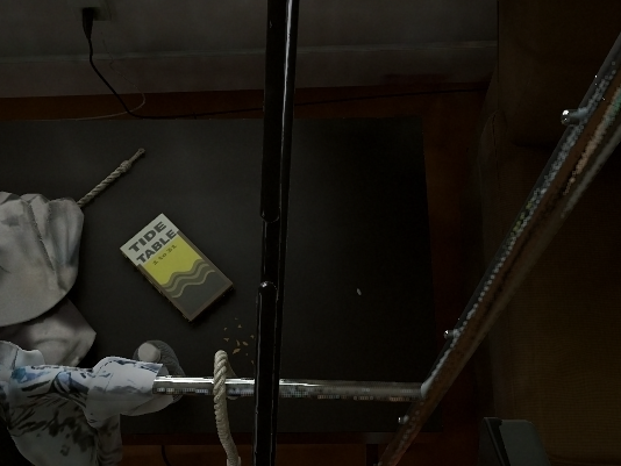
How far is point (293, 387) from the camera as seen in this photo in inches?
35.67

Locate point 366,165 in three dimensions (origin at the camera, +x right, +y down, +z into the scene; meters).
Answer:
(0.098, -0.118, 1.491)

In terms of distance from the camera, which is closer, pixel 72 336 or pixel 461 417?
pixel 72 336

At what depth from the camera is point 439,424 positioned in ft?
4.308

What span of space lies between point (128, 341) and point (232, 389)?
498 mm

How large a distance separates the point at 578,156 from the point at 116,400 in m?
0.637

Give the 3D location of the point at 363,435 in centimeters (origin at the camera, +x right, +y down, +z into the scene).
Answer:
(8.2, 31.4, 132.9)

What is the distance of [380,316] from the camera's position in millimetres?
1381

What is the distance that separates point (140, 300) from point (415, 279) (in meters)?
0.452

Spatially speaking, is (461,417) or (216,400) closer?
(216,400)

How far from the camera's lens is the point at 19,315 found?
1304 mm

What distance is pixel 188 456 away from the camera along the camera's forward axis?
68.18 inches

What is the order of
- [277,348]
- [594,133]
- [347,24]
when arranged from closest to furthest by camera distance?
[277,348] → [594,133] → [347,24]

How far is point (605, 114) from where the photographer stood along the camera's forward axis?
386 millimetres

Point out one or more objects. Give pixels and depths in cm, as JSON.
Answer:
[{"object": "white patterned cloth", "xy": [55, 436], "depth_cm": 105.5}, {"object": "clothes rack", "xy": [604, 121], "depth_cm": 39.1}, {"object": "book", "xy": [186, 285], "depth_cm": 137.8}, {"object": "twisted cord", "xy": [97, 191], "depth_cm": 145.5}, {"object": "glossy black rod", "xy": [265, 339], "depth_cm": 29.2}, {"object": "white rope", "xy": [221, 408], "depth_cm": 90.1}]

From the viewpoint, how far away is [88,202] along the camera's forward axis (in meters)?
1.455

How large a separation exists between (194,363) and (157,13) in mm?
844

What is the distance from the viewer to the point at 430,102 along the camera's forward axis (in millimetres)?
2076
